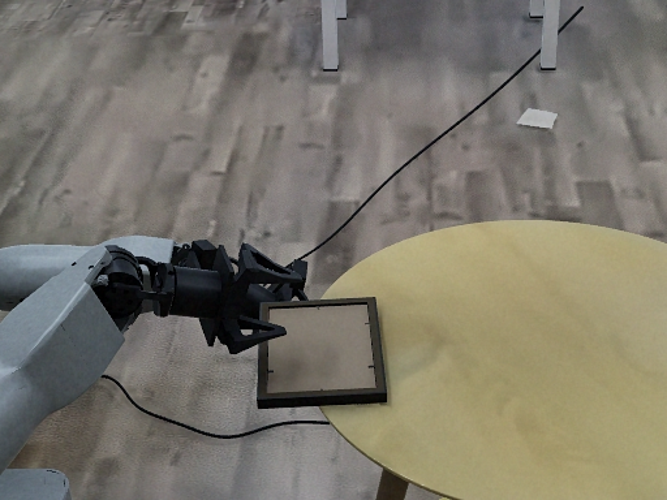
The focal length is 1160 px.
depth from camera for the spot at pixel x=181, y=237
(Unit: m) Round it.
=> 3.1 meters
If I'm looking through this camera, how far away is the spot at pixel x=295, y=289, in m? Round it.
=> 1.9 meters
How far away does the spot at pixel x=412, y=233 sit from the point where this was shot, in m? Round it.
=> 3.1 meters
